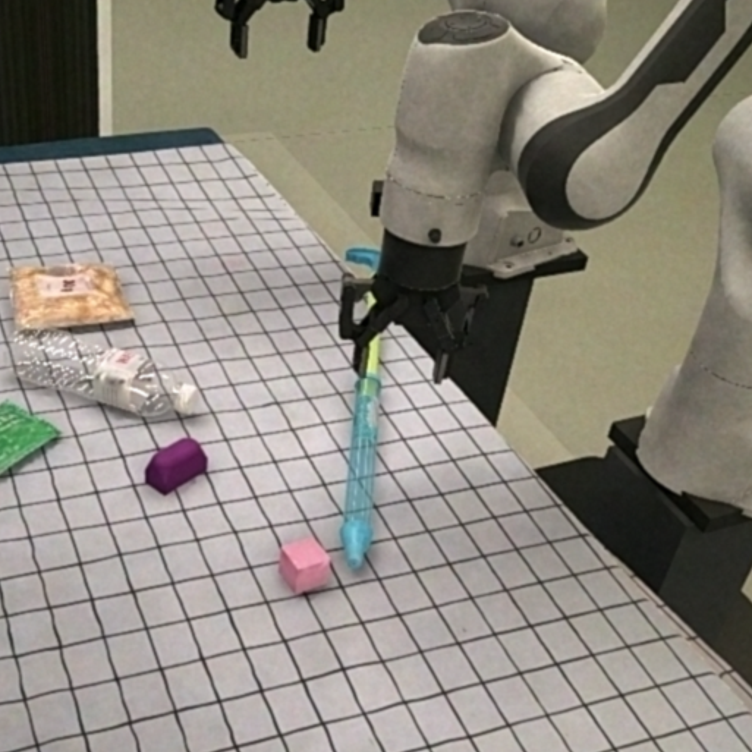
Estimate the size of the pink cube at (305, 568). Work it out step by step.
Real span ≈ 4.4 cm
Endpoints: (297, 542), (312, 587)
Apparent span = √((312 - 297)² + (587 - 542)²) = 47 px
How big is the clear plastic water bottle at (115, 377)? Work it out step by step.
Real span ≈ 20.3 cm
Endpoints: (4, 343), (177, 396)
Apparent span = √((177 - 4)² + (396 - 343)²) = 181 px
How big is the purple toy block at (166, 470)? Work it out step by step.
Real span ≈ 6.8 cm
Endpoints: (145, 483), (201, 449)
Apparent span = √((201 - 145)² + (483 - 449)²) = 66 px
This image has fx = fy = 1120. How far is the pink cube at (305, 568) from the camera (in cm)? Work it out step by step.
Distance = focal length × real span / apparent span = 1120 × 4.4 / 47 = 104.9 cm
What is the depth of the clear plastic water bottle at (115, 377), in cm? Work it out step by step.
Distance = focal length × real span / apparent span = 1120 × 20.3 / 181 = 125.6 cm
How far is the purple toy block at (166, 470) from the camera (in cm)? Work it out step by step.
Distance = focal length × real span / apparent span = 1120 × 6.8 / 66 = 115.4 cm
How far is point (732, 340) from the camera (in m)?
1.096
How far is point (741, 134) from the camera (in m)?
1.055
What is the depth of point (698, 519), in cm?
117.8
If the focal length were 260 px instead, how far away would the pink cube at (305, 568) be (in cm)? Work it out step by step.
Distance = focal length × real span / apparent span = 260 × 4.4 / 47 = 24.3 cm
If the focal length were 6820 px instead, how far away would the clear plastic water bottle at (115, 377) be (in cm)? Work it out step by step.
Distance = focal length × real span / apparent span = 6820 × 20.3 / 181 = 764.9 cm
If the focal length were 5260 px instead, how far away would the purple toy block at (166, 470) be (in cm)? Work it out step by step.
Distance = focal length × real span / apparent span = 5260 × 6.8 / 66 = 541.9 cm
